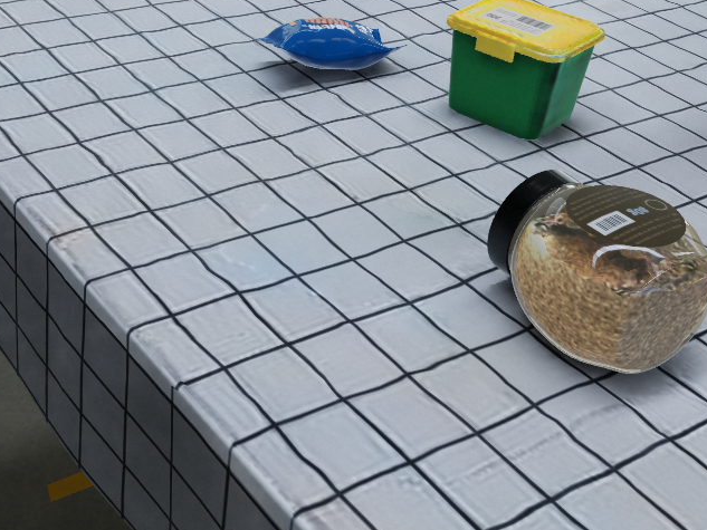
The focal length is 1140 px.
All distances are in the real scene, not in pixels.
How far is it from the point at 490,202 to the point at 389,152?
0.265 feet

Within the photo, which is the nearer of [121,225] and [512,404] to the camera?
[512,404]

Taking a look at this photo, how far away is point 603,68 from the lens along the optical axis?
88.4 cm

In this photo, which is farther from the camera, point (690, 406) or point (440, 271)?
point (440, 271)

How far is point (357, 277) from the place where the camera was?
61.4 cm

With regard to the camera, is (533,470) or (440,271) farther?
(440,271)

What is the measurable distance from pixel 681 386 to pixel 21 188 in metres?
0.379

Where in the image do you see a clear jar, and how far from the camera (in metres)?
[615,312], 0.530 metres

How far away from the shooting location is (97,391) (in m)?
0.604

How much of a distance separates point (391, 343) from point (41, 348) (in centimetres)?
22.1

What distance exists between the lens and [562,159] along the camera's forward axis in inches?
29.63

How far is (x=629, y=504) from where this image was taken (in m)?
0.495

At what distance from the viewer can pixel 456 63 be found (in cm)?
77.4

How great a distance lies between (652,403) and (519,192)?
0.400 feet

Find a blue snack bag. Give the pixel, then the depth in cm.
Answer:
(317, 41), 79.8 cm

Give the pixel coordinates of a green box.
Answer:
(527, 114)

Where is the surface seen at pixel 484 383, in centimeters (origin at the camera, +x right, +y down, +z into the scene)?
(6.2, 5.6, 55.1)

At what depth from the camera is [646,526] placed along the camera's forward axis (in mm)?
485

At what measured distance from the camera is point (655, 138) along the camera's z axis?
2.591 ft

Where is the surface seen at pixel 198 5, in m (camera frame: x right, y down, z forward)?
(-0.126, -0.212, 0.920)
